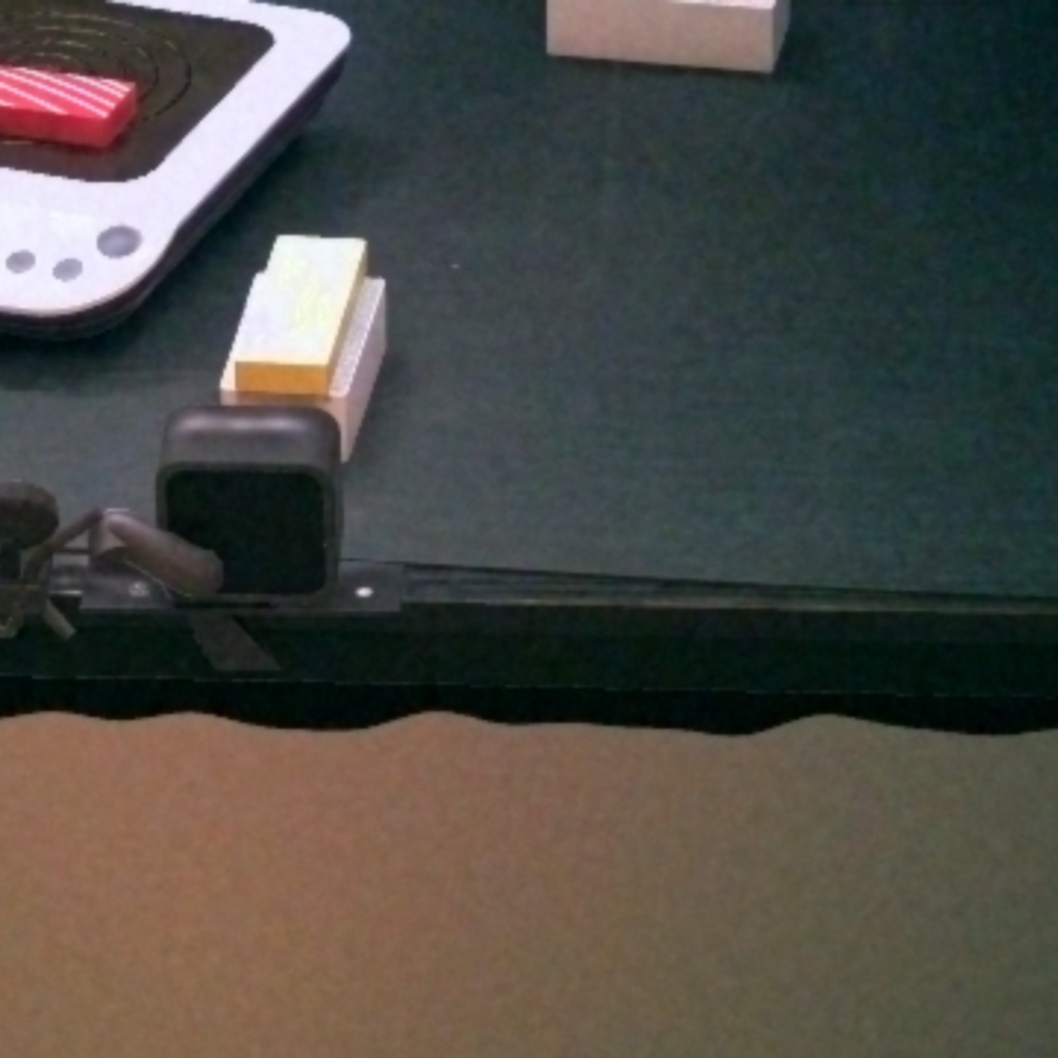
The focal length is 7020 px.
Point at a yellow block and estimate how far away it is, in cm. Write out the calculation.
Location: (324, 295)
Opposite edges: (255, 300), (346, 331)
Apparent span = sqrt((346 - 255)**2 + (331 - 300)**2) = 96 px
Actual span ~ 2.7 cm
Depth = focal length * actual span / apparent span = 7020 * 2.7 / 96 = 197.4 cm
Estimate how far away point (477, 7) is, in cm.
215.7
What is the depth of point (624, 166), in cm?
205.8
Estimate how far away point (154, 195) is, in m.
1.973
